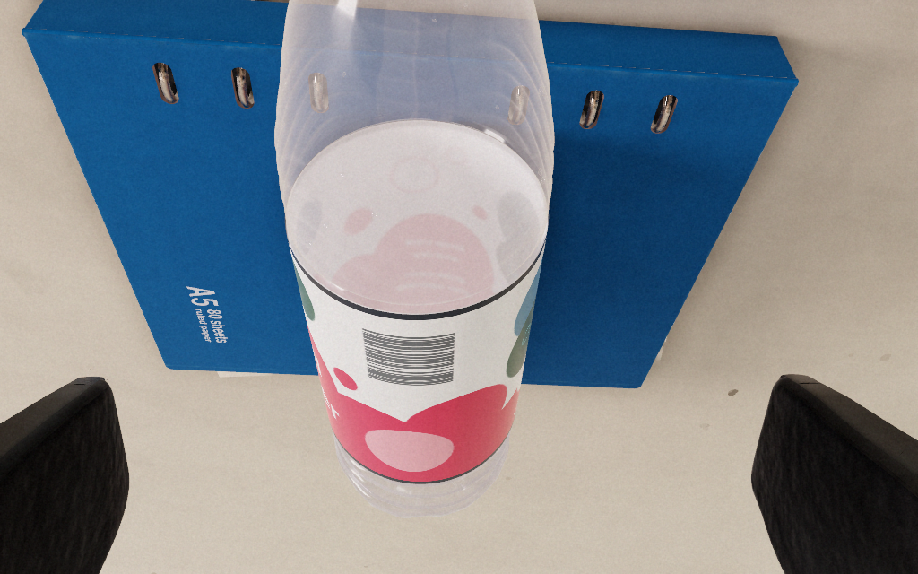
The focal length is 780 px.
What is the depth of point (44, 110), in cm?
22.8
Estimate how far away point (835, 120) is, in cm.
23.0
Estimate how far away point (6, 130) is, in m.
0.233
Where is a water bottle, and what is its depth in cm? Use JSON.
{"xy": [396, 140], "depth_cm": 13.5}
